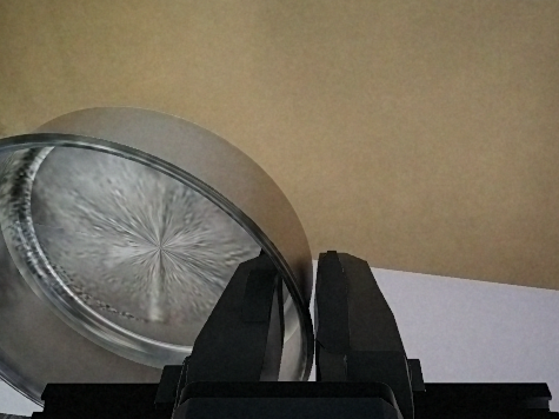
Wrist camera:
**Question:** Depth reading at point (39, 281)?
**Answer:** 0.180 metres

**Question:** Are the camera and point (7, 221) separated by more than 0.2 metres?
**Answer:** No

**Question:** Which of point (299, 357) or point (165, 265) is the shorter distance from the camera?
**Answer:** Point (299, 357)

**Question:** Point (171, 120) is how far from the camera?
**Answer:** 0.135 metres

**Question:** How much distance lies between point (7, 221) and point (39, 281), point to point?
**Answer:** 0.022 metres

